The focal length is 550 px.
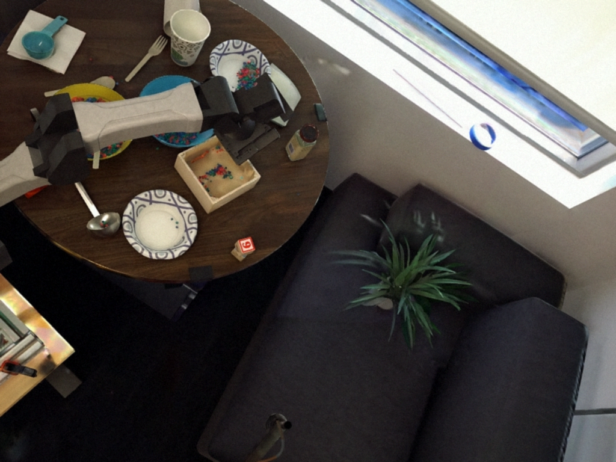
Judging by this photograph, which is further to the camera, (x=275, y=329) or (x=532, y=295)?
(x=532, y=295)

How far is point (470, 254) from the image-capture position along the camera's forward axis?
200.0 centimetres

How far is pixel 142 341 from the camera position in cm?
208.2

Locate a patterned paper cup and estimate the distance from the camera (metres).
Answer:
[192,30], 1.290 metres

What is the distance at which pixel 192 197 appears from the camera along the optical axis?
1.221 m

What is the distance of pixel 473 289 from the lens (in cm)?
199.2

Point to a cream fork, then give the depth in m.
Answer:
(154,52), 1.301 m

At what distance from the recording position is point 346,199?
217.3 cm

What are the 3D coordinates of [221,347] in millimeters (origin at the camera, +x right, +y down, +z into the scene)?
(-342, 457, 2173)

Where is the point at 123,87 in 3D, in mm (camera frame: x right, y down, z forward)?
(-416, -324, 1247)

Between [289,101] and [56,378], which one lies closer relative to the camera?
[289,101]

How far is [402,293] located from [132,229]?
0.954 m

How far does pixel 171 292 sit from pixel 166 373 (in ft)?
1.548

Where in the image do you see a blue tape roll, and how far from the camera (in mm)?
(485,147), 1805 mm

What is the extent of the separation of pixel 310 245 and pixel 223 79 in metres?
1.251

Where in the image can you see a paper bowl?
[154,213]

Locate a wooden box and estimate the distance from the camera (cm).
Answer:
(212, 159), 126.1 cm

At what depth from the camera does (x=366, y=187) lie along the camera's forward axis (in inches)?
87.49

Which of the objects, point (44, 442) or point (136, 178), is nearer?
point (136, 178)

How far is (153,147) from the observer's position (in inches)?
48.28

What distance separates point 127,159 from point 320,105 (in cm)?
50.4

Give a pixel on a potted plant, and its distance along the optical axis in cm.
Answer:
[406,291], 185.8 cm

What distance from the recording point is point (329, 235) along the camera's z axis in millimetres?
2086
